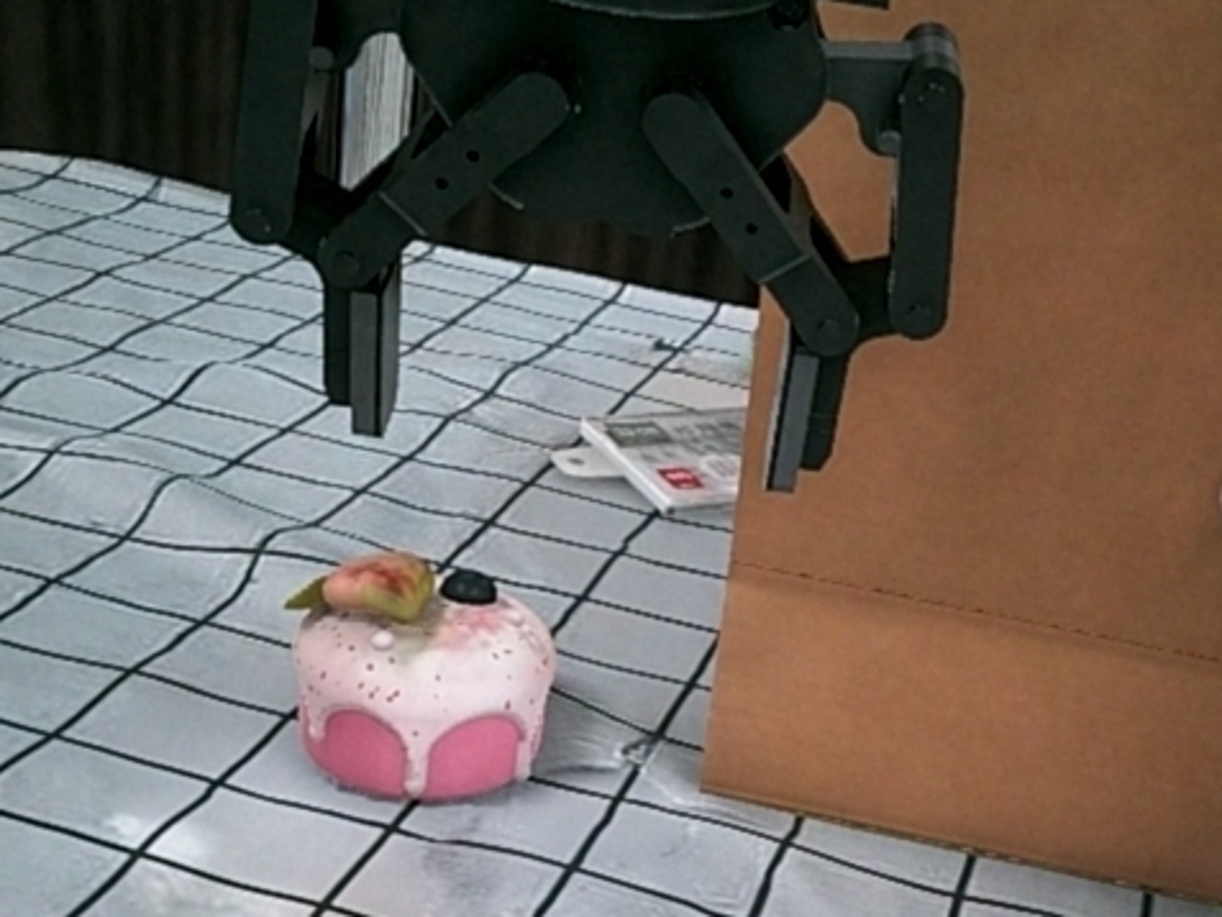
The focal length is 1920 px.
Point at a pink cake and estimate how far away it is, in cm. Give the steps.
Position in the image: (431, 685)
Edge pixels: (300, 690), (555, 656)
Span in pixels = sqrt((555 - 300)**2 + (690 - 656)**2) = 257 px
True span ~ 6.6 cm
Distance from the camera = focal length * true span / span in pixels = 1920 * 6.6 / 257 = 49.3 cm
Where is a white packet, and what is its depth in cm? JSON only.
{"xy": [698, 464], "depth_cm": 71.2}
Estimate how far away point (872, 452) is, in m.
0.48
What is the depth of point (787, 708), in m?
0.51
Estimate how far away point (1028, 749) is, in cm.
50.0
